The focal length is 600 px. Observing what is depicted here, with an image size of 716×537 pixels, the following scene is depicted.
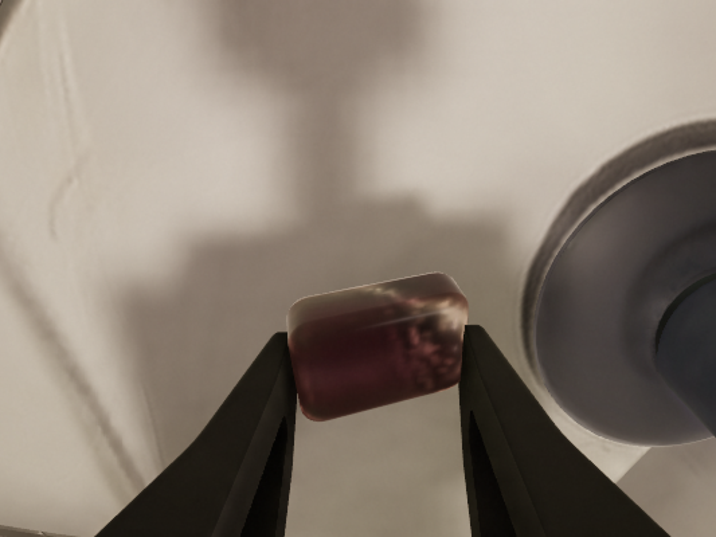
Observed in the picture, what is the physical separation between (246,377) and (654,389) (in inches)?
6.31

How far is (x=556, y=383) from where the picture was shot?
0.20 meters

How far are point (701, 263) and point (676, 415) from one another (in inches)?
2.26

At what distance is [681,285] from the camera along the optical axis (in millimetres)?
187

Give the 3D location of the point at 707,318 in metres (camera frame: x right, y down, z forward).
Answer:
(0.101, 0.015, 0.170)

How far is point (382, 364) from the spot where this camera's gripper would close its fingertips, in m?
0.007

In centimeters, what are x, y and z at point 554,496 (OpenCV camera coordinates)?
(2.1, 2.5, 6.5)

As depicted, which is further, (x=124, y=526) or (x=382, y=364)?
(x=382, y=364)

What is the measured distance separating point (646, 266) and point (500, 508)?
0.387ft

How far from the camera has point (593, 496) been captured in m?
0.07

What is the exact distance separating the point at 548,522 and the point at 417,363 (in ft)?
0.16

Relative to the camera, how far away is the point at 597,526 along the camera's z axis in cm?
6.1

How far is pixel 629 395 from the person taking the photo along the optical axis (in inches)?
7.94

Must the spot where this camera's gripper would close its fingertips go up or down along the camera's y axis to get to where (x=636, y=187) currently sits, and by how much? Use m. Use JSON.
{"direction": "up", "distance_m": 0.040}

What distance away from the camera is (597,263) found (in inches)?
7.29

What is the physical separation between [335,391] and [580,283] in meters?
0.11

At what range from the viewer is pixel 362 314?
10.4 cm

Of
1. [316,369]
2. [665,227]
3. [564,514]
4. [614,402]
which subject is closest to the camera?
[564,514]

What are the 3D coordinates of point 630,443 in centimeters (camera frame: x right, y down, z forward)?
(10.0, 6.4, 21.7)

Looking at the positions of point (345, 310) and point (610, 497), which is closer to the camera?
point (610, 497)

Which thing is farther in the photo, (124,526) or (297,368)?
(297,368)

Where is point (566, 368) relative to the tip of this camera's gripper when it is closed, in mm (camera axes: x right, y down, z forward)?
(66, 18, 86)

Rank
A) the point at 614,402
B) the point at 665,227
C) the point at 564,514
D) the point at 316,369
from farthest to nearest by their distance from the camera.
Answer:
the point at 614,402 > the point at 665,227 > the point at 316,369 > the point at 564,514

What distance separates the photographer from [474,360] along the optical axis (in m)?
0.10

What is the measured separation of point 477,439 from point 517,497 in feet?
0.10

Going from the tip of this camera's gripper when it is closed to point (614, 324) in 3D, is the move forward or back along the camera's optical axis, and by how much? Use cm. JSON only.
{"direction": "forward", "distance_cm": 7.7}

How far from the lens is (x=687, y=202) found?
17.9cm
